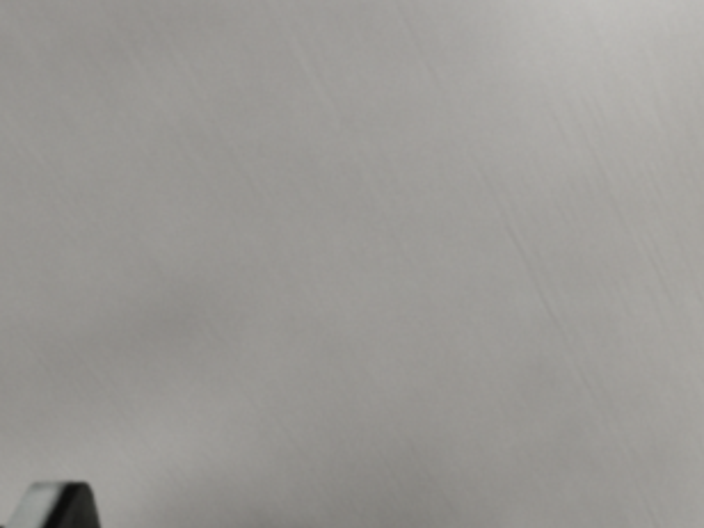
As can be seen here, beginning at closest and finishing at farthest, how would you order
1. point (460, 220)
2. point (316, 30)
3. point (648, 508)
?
point (316, 30) → point (460, 220) → point (648, 508)

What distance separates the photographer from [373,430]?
11.54 inches

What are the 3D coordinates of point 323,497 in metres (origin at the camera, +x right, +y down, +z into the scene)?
(-0.010, 0.086, 0.307)

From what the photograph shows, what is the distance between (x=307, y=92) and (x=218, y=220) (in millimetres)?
50

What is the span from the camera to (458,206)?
0.842ft

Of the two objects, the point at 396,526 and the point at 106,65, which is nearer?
the point at 106,65

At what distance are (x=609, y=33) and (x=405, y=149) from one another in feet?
0.22

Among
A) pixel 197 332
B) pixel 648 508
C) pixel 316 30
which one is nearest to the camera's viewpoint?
pixel 316 30

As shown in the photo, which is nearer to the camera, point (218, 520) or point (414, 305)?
point (414, 305)

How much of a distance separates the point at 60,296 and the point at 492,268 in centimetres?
14.0

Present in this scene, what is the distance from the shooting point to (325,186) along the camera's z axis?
25.7cm

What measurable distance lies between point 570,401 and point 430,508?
67 mm

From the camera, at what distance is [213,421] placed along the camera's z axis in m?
0.29

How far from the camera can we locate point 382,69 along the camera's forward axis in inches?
9.48

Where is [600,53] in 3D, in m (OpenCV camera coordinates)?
(0.070, -0.060, 0.235)

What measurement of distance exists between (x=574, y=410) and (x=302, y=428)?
0.10 m

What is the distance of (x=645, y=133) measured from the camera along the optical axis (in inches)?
9.59

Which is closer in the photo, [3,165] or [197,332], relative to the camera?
[3,165]

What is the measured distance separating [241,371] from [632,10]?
0.17 meters

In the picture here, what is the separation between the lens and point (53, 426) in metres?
0.30

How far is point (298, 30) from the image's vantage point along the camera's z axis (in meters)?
0.24

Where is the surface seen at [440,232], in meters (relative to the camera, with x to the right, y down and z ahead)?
(0.028, -0.010, 0.260)

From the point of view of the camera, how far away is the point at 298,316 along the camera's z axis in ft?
0.91
